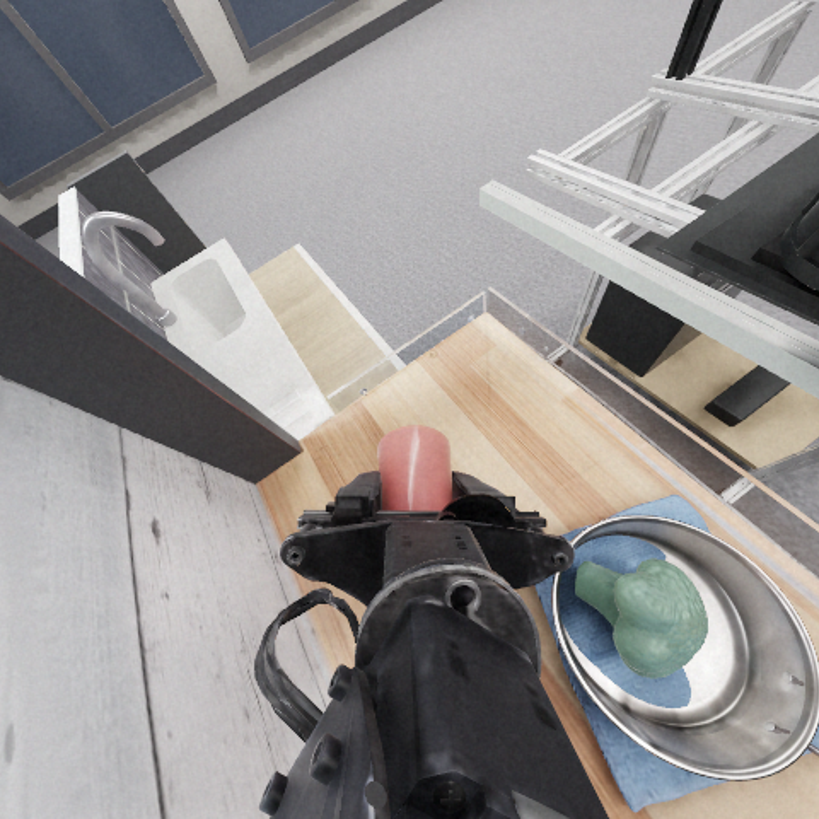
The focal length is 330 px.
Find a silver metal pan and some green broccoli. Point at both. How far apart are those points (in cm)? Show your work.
Silver metal pan: pixel (719, 727), depth ≈ 14.3 cm
Green broccoli: pixel (654, 599), depth ≈ 13.2 cm
Offset across the image ≈ 7.3 cm
Depth offset = 14.3 − 13.2 = 1.1 cm
Straight-line distance = √(offset across the image² + depth offset²) = √(7.3² + 1.1²) = 7.4 cm
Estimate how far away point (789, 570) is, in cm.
17.1
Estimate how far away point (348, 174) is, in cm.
166.6
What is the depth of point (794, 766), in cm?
14.2
